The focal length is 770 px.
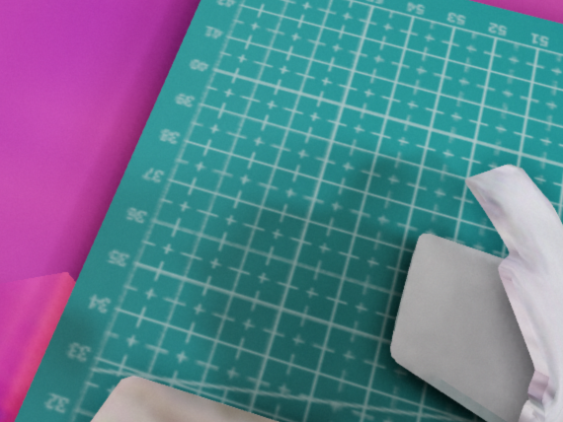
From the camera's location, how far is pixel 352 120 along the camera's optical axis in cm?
17.0

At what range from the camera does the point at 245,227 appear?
0.157 meters

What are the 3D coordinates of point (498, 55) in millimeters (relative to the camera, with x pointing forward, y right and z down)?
(180, 50, -36)

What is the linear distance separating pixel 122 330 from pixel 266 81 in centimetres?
6.5

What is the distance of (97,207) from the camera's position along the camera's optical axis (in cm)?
16.4

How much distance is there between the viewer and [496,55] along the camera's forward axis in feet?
0.592

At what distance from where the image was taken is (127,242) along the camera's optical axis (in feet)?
0.504

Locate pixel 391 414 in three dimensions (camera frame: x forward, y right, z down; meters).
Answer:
(0.143, 0.020, 0.037)

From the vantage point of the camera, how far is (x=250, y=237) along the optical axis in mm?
156

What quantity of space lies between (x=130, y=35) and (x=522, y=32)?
0.093 metres

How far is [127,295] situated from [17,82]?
0.063m

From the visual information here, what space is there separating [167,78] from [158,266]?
0.046 metres

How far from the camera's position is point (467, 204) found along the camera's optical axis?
163 mm

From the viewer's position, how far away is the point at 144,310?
14.8cm

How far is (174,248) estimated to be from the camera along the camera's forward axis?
15.4 centimetres

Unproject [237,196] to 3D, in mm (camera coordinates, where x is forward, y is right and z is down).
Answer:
(160, -9, -3)
